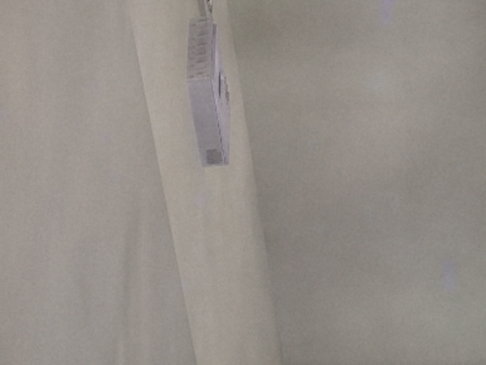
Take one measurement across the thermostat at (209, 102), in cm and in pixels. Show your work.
True span ≈ 14.0 cm
Edge pixels: (195, 17), (220, 165)
Apparent span = √((220 − 195)² + (165 − 17)²) = 150 px
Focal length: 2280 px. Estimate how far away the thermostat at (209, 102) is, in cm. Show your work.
Depth = focal length × true span ÷ apparent span = 2280 × 14.0 ÷ 150 = 212.8 cm
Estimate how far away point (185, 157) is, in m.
1.994
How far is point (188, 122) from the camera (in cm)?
203.3
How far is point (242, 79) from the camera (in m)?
2.562
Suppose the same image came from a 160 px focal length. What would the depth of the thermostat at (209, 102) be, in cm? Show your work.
Depth = focal length × true span ÷ apparent span = 160 × 14.0 ÷ 150 = 14.9 cm
